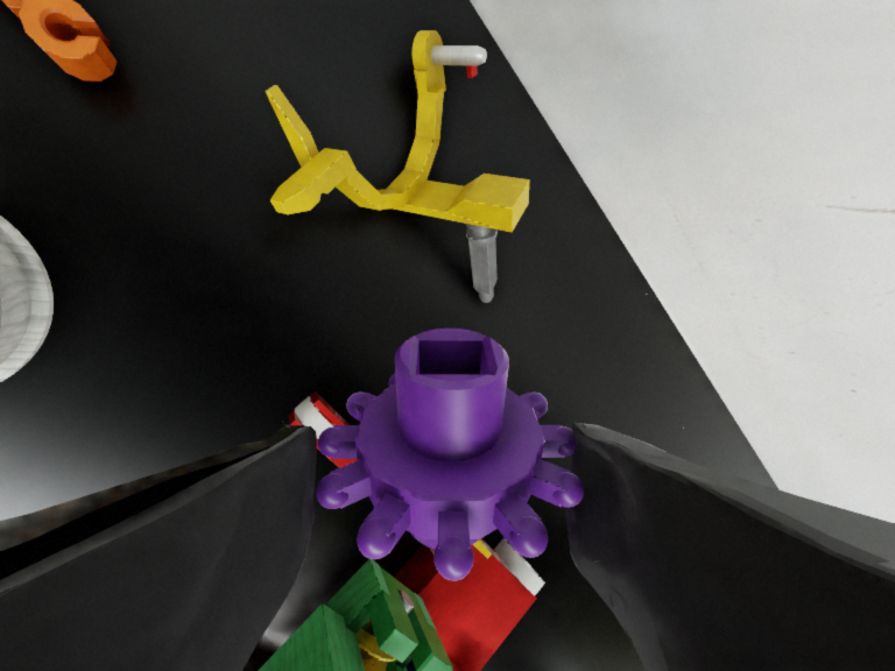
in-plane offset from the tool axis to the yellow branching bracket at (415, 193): left: 1.8 cm, then up: 8.6 cm
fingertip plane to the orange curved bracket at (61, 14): 7.2 cm
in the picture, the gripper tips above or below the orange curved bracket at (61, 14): below
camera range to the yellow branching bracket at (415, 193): 19.9 cm
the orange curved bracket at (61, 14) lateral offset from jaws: left: 13.6 cm
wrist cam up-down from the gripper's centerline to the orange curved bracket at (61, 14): up: 13.1 cm
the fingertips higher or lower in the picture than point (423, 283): lower
